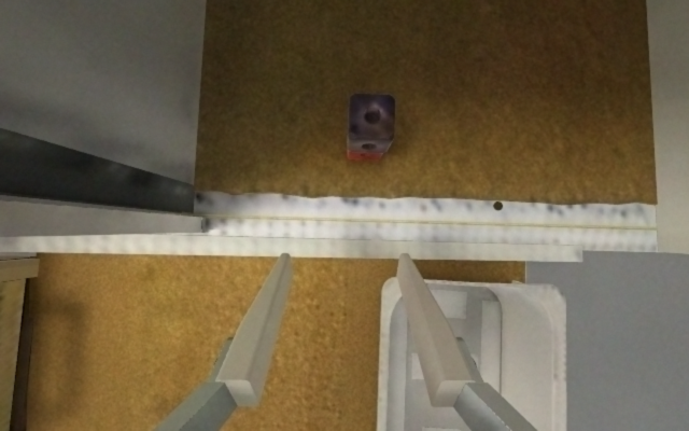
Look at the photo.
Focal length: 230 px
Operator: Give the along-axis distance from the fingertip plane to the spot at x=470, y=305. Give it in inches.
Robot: Around 7.6 inches.
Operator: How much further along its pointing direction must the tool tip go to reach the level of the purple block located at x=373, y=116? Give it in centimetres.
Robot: Around 8.2 centimetres.
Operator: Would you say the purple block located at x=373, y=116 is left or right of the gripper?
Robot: Right.
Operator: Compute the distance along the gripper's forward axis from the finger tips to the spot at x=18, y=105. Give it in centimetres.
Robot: Around 0.9 centimetres.
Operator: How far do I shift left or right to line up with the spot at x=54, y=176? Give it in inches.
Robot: Left 5.9 inches.
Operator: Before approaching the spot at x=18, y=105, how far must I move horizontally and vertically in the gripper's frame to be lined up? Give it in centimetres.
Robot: Left 14.8 centimetres, up 8.7 centimetres.
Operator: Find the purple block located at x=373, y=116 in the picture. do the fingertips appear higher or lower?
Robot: Lower.
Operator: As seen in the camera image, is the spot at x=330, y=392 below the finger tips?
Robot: Yes.
